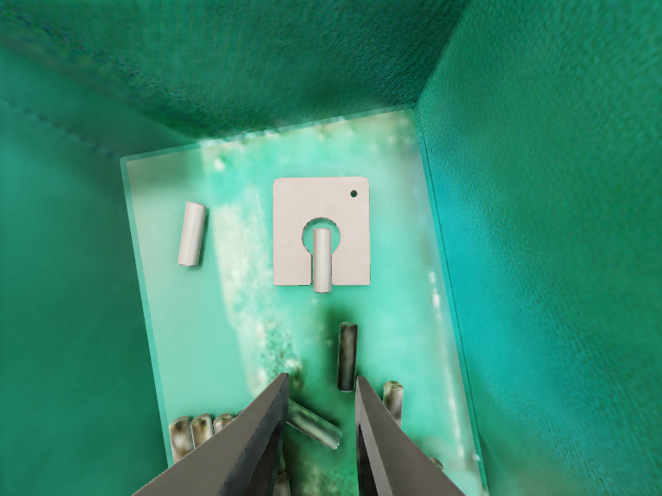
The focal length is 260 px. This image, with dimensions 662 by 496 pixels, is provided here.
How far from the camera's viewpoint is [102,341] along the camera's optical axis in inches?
4.50

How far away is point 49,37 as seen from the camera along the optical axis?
0.075m

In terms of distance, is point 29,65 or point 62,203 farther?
point 62,203

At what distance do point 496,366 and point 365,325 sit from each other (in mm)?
60

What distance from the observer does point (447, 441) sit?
136 millimetres

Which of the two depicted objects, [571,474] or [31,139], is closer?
[571,474]

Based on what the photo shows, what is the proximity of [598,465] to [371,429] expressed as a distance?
6.1 centimetres

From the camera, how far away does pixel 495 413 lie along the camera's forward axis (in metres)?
0.113

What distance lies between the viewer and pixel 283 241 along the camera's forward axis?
133 mm

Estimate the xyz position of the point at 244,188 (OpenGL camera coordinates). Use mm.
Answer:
(-47, 33, -141)

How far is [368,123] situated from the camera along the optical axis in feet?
0.458

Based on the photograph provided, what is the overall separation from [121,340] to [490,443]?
0.600 ft

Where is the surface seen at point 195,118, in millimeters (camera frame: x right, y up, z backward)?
(-63, 61, -120)

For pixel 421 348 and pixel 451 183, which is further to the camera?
pixel 421 348

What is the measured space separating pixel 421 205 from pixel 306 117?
3.00 inches

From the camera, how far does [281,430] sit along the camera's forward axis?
0.282 feet

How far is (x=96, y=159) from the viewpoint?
127 millimetres
